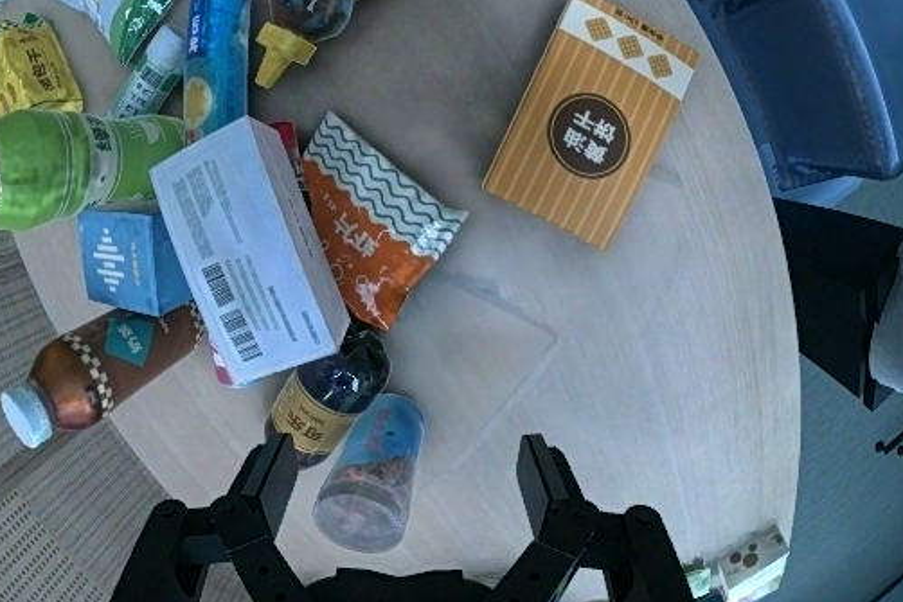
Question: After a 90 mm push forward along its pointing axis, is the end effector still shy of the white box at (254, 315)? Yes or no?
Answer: No

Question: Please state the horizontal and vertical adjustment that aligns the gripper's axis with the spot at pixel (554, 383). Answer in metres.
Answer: 0.105 m right, 0.046 m down

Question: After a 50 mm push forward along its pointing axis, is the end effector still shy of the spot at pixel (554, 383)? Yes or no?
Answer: Yes

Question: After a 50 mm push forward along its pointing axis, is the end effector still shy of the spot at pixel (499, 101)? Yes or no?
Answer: Yes

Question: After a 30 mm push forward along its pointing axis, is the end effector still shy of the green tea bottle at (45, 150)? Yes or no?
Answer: No

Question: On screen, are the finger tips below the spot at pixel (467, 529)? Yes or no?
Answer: No

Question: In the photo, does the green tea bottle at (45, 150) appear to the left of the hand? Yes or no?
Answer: Yes

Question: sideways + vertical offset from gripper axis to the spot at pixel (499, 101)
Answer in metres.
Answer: 0.055 m right, 0.148 m up

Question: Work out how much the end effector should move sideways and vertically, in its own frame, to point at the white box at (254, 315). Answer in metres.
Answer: 0.077 m left, 0.034 m up

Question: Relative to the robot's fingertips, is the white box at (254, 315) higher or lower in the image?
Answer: Higher

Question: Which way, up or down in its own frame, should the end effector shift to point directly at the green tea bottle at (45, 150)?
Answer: Up

